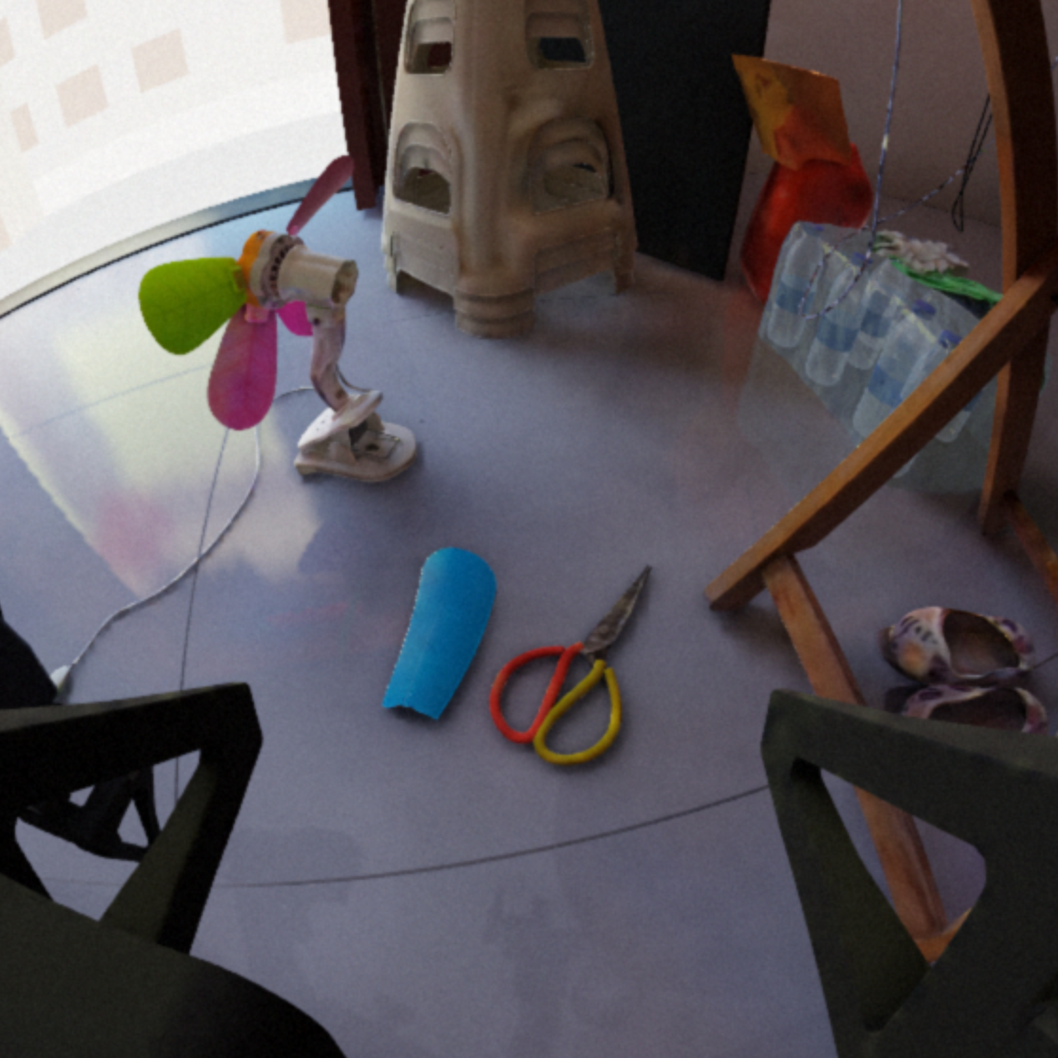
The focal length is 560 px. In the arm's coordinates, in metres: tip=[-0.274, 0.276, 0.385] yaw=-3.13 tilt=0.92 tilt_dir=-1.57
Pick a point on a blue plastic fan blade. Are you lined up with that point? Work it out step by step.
Blue plastic fan blade: at (425, 647)
Spot straight below the gripper: (535, 869)
Gap right in the picture: about -0.095 m
Gap up in the picture: about 0.177 m
Picture right, in the arm's axes = (cos(yaw), sin(yaw)) = (cos(-3.13), sin(-3.13)) = (-1.000, -0.012)
Picture up, in the arm's axes = (-sin(yaw), cos(yaw)) = (0.012, -1.000)
Move = gap right * picture right + gap up * picture up = -0.095 * (-1.000, -0.012) + 0.177 * (0.012, -1.000) = (0.097, -0.176) m
New position = tip + move = (-0.274, 0.276) + (0.097, -0.176) = (-0.177, 0.100) m
Distance to move = sqrt(0.097^2 + (-0.176)^2) = 0.201 m
Lined up (within 0.02 m)? 0.201 >= 0.02, so no
